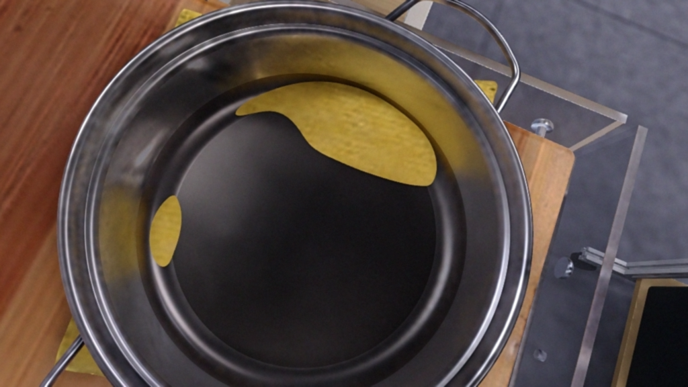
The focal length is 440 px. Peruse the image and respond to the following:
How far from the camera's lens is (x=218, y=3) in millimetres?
144

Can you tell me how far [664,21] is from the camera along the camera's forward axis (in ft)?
2.88

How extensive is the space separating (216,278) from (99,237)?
0.03m

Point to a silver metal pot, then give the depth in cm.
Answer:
(440, 279), 12.1 cm

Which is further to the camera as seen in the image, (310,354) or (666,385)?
(666,385)

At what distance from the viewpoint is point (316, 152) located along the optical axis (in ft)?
0.41

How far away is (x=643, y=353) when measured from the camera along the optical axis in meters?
0.63

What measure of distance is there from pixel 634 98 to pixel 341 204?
3.020 feet

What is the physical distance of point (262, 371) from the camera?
113 mm

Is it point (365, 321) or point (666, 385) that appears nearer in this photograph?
point (365, 321)

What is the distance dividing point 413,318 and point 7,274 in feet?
0.37

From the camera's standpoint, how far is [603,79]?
2.752ft

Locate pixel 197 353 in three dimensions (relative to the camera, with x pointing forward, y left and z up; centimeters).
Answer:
(11.1, 3.7, -4.0)

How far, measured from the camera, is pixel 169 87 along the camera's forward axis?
105 mm

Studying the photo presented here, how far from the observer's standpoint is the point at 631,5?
34.59 inches

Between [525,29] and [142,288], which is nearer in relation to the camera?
[142,288]

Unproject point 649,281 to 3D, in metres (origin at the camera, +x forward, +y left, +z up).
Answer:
(0.674, -0.467, -0.135)

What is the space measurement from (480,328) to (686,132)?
0.97m
